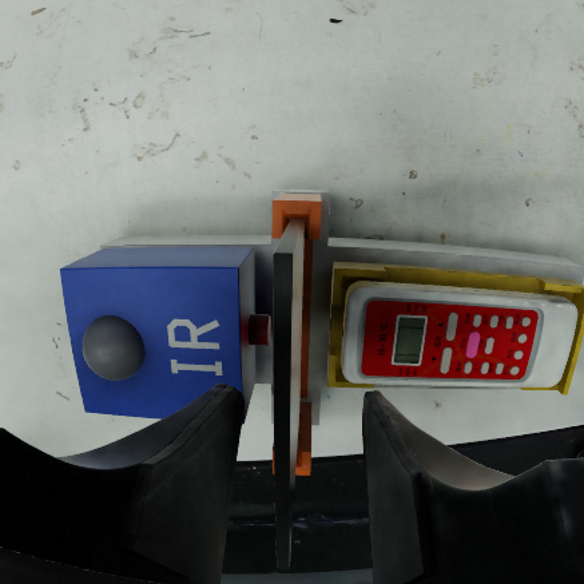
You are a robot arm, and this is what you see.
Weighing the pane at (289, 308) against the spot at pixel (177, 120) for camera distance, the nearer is the pane at (289, 308).
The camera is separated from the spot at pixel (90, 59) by 23.3 cm.
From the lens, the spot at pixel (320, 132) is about 24.2 cm away.
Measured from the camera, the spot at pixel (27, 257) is 27.1 cm away.
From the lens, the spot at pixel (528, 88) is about 22.4 cm away.
